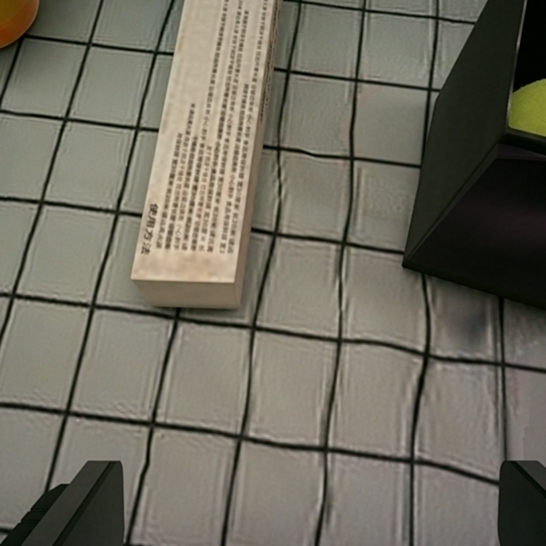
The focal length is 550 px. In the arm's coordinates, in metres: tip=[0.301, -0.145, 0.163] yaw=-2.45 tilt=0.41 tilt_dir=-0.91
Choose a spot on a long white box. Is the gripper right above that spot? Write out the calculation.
Long white box: at (209, 217)
Where the gripper would land: (290, 474)
Gap right in the picture ~ -0.034 m
Gap up in the picture ~ 0.098 m
Picture right, in the arm's axes = (cos(yaw), sin(yaw)) = (cos(-2.45), sin(-2.45)) = (-0.770, -0.638)
Picture up, in the arm's axes = (-sin(yaw), cos(yaw)) = (0.638, -0.770)
Move = gap right * picture right + gap up * picture up = -0.034 * (-0.770, -0.638) + 0.098 * (0.638, -0.770) = (0.089, -0.054) m
Target = tip + move = (0.301, -0.145) + (0.089, -0.054) = (0.390, -0.199) m
Distance to move = sqrt(0.089**2 + (-0.054)**2) = 0.104 m
Lined up (within 0.02 m)? 0.104 >= 0.02, so no
